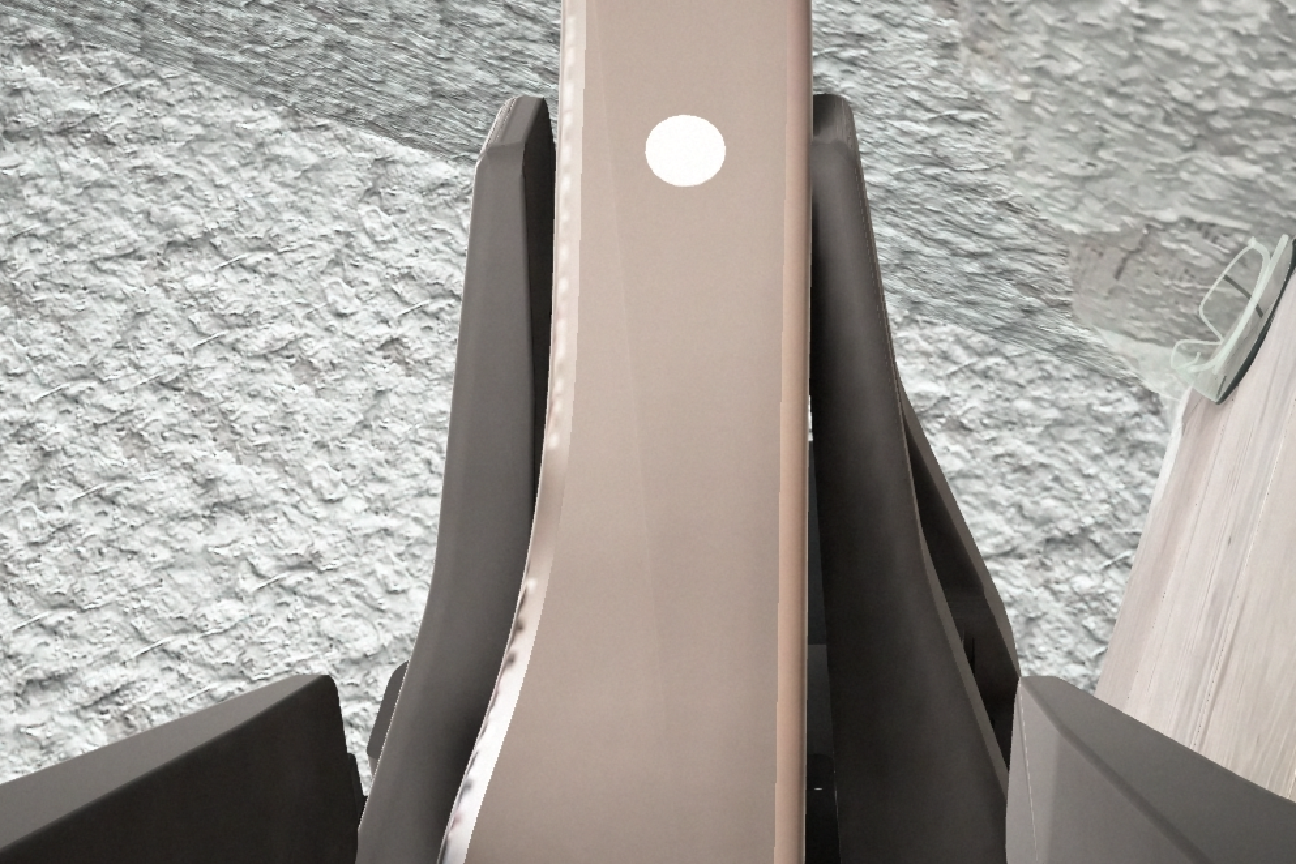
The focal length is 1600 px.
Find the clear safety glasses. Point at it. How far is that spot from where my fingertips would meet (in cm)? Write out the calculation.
Where the fingertips would meet: pixel (680, 754), depth ~ 11.2 cm
Clear safety glasses: pixel (1269, 257), depth ~ 100.8 cm
Ahead = object depth - fingertip depth = 100.8 - 11.2 = 89.6 cm
Right of the fingertips ~ 30.7 cm
Down from the fingertips ~ -21.5 cm
Distance = sqrt(ahead**2 + right**2 + down**2) = sqrt(89.6**2 + 30.7**2 + (-21.5)**2) = 97.1 cm
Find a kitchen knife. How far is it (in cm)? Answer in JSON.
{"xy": [580, 786], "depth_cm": 10.0}
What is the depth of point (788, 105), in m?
0.12
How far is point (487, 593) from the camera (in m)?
0.12
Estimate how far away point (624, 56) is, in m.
0.12
